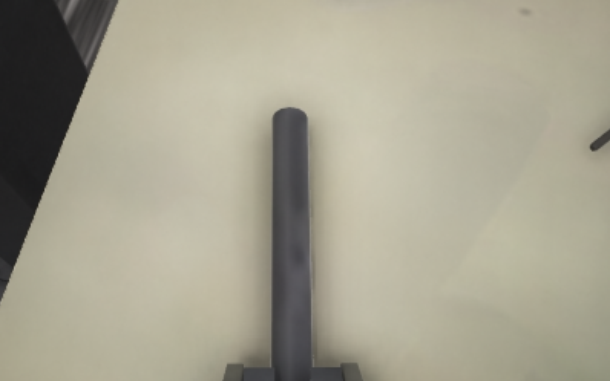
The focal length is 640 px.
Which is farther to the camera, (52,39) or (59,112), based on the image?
(59,112)

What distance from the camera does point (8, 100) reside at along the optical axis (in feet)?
1.675

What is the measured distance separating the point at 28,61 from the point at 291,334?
0.456 m

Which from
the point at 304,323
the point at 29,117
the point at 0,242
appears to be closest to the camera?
the point at 304,323

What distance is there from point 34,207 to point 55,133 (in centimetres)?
7.6

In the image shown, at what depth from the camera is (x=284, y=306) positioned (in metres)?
0.166

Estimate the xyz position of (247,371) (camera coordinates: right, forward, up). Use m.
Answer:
(-0.014, 0.155, -0.044)

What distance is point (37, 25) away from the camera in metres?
0.534

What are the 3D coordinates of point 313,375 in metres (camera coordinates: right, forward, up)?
(0.002, 0.153, -0.045)

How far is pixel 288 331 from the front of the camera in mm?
163

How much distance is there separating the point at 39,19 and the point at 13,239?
30.9 cm

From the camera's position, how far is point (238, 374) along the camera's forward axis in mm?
152

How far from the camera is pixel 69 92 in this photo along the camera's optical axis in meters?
0.619

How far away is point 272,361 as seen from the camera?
0.163 meters

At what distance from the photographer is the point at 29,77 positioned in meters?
0.537

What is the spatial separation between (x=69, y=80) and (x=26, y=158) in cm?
9.8

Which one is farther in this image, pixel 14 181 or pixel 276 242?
pixel 14 181
